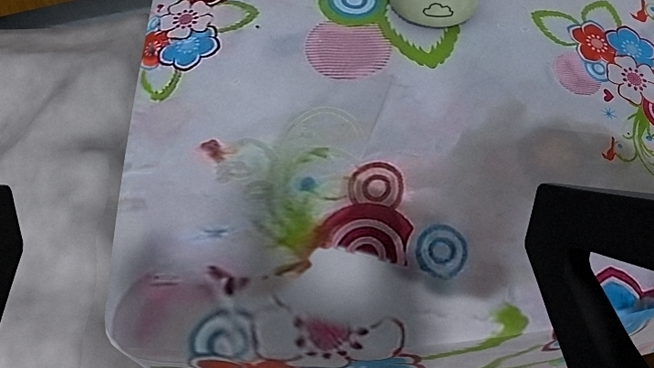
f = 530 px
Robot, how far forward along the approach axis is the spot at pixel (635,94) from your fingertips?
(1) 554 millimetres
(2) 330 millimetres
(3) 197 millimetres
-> (3) 197 millimetres
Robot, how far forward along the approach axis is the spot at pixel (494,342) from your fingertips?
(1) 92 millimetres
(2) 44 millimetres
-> (1) 92 millimetres
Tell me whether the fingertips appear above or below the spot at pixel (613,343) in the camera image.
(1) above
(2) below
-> (1) above
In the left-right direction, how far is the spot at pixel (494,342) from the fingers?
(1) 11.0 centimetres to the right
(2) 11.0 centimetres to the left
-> (1) 11.0 centimetres to the right
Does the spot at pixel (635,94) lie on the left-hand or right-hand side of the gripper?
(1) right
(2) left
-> (1) right
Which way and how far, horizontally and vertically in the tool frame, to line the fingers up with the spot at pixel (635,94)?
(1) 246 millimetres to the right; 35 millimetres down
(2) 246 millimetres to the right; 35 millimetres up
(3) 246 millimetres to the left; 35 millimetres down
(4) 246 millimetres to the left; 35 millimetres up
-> (1) 246 millimetres to the right; 35 millimetres down
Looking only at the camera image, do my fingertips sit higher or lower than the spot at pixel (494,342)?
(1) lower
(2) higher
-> (2) higher
